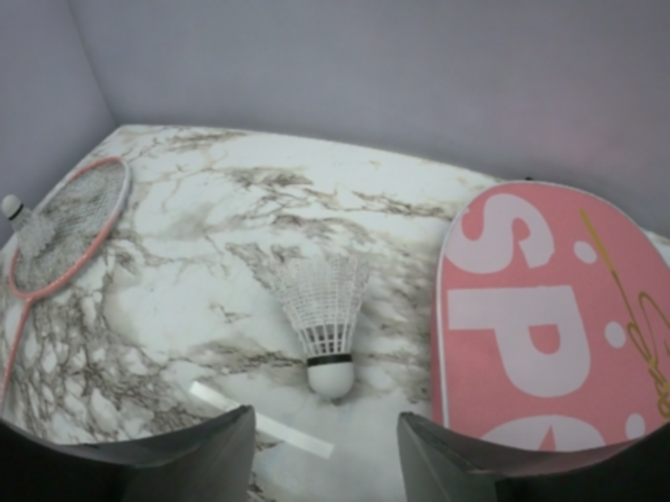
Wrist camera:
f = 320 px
[request] whats closer to the camera point (376, 92) or point (496, 22)
[reply] point (496, 22)
[request] whats closer to the camera point (559, 137) or point (126, 411)
[reply] point (126, 411)
[request] whats closer to the camera point (665, 162) or the white shuttlecock at pixel (8, 204)
[reply] point (665, 162)
[request] whats closer to the camera point (373, 174) or point (176, 357)
[reply] point (176, 357)
[request] Kindly provide the distance between the white shuttlecock at pixel (8, 204) and the badminton racket at pixel (104, 233). (Unit: centimetres)
[reply] 14.5 cm
[request] At what distance from the camera does the badminton racket at pixel (104, 233) appear (centimetres)?
[reply] 27.2 cm
